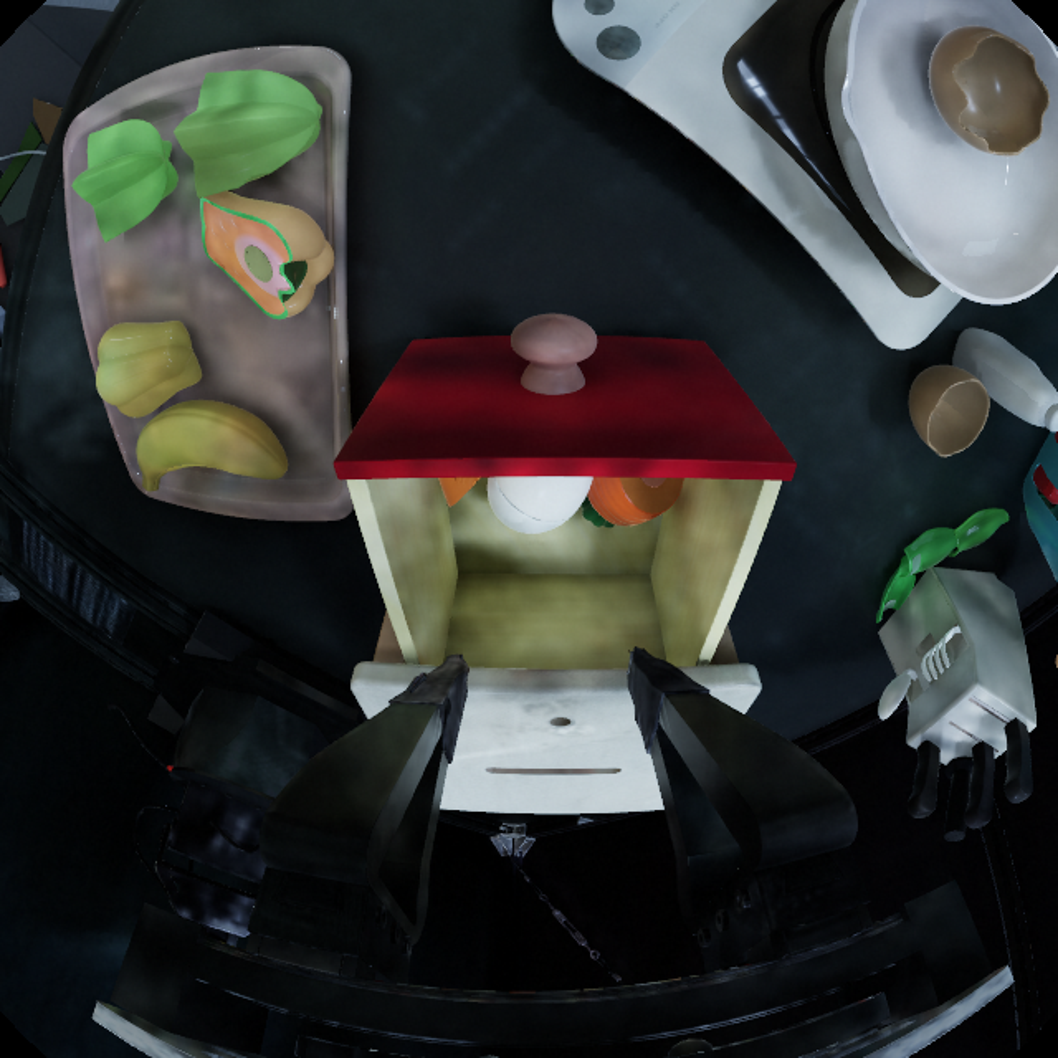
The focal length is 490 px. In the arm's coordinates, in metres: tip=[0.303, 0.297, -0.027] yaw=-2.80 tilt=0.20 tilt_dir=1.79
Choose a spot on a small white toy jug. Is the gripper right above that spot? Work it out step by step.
Small white toy jug: pixel (1019, 374)
Where the gripper would land: (548, 520)
Offset right in the picture ≈ 0.202 m
Offset up in the picture ≈ 0.083 m
Picture right, in the arm's axes = (cos(yaw), sin(yaw)) = (cos(-2.80), sin(-2.80)) = (-0.942, -0.335)
Picture up, in the arm's axes = (-sin(yaw), cos(yaw)) = (0.335, -0.942)
Move = offset right × picture right + offset up × picture up = 0.202 × (-0.942, -0.335) + 0.083 × (0.335, -0.942) = (-0.162, -0.146) m
New position = tip + move = (0.303, 0.297) + (-0.162, -0.146) = (0.141, 0.151) m
Length of the move = √((-0.162)² + (-0.146)²) = 0.218 m
Lined up (within 0.02 m)? 0.218 ≥ 0.02, so no
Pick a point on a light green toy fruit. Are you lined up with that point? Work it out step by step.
Light green toy fruit: pixel (139, 159)
Where the gripper would land: (548, 520)
Offset right in the picture ≈ -0.143 m
Offset up in the picture ≈ 0.150 m
Picture right, in the arm's axes = (cos(yaw), sin(yaw)) = (cos(-2.80), sin(-2.80)) = (-0.942, -0.335)
Picture up, in the arm's axes = (-sin(yaw), cos(yaw)) = (0.335, -0.942)
Move = offset right × picture right + offset up × picture up = -0.143 × (-0.942, -0.335) + 0.150 × (0.335, -0.942) = (0.185, -0.093) m
New position = tip + move = (0.303, 0.297) + (0.185, -0.093) = (0.488, 0.204) m
Length of the move = √(0.185² + (-0.093)²) = 0.207 m
Lined up (within 0.02 m)? 0.207 ≥ 0.02, so no
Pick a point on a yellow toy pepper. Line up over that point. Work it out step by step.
Yellow toy pepper: pixel (151, 354)
Where the gripper would land: (548, 520)
Offset right in the picture ≈ -0.177 m
Offset up in the picture ≈ 0.067 m
Picture right, in the arm's axes = (cos(yaw), sin(yaw)) = (cos(-2.80), sin(-2.80)) = (-0.942, -0.335)
Picture up, in the arm's axes = (-sin(yaw), cos(yaw)) = (0.335, -0.942)
Move = offset right × picture right + offset up × picture up = -0.177 × (-0.942, -0.335) + 0.067 × (0.335, -0.942) = (0.189, -0.004) m
New position = tip + move = (0.303, 0.297) + (0.189, -0.004) = (0.492, 0.293) m
Length of the move = √(0.189² + (-0.004)²) = 0.189 m
Lined up already (within 0.02 m)? 0.189 ≥ 0.02, so no
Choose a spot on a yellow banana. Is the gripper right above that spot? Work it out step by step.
Yellow banana: pixel (169, 437)
Where the gripper would land: (548, 520)
Offset right in the picture ≈ -0.172 m
Offset up in the picture ≈ 0.029 m
Picture right, in the arm's axes = (cos(yaw), sin(yaw)) = (cos(-2.80), sin(-2.80)) = (-0.942, -0.335)
Picture up, in the arm's axes = (-sin(yaw), cos(yaw)) = (0.335, -0.942)
Move = offset right × picture right + offset up × picture up = -0.172 × (-0.942, -0.335) + 0.029 × (0.335, -0.942) = (0.172, 0.030) m
New position = tip + move = (0.303, 0.297) + (0.172, 0.030) = (0.475, 0.327) m
Length of the move = √(0.172² + 0.030²) = 0.175 m
Lined up (within 0.02 m)? 0.175 ≥ 0.02, so no
